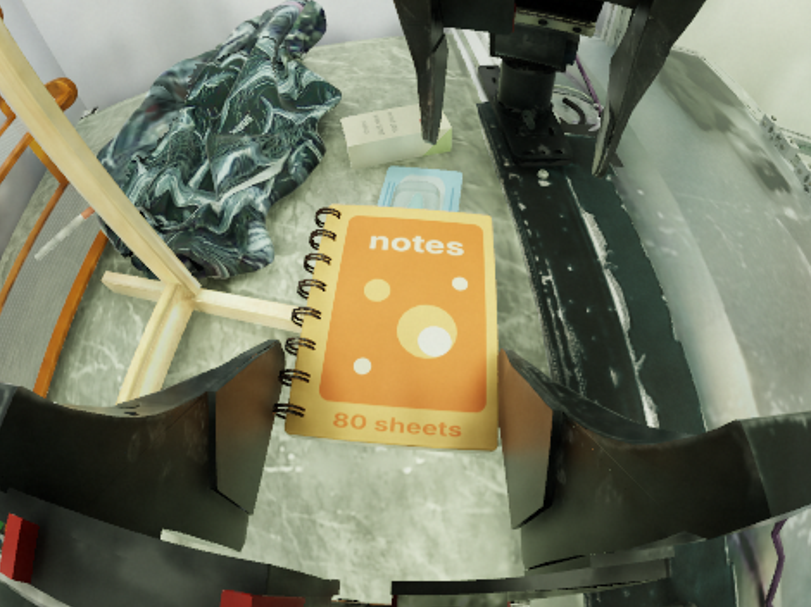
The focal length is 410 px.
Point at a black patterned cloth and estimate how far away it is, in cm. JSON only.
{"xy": [187, 161], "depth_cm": 35.9}
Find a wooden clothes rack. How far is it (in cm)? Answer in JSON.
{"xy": [178, 285], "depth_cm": 29.5}
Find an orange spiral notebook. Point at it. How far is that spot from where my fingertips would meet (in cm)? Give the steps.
Where the fingertips would meet: at (388, 341), depth ≈ 14.4 cm
Orange spiral notebook: at (406, 290), depth ≈ 16.0 cm
Ahead = object depth - fingertip depth = 16.0 - 14.4 = 1.6 cm
Right of the fingertips ≈ 0.7 cm
Down from the fingertips ≈ -2.0 cm
Distance = √(ahead² + right² + down²) = √(1.6² + 0.7² + (-2.0)²) = 2.7 cm
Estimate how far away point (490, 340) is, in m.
0.151
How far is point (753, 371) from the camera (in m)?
0.273
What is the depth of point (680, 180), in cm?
37.0
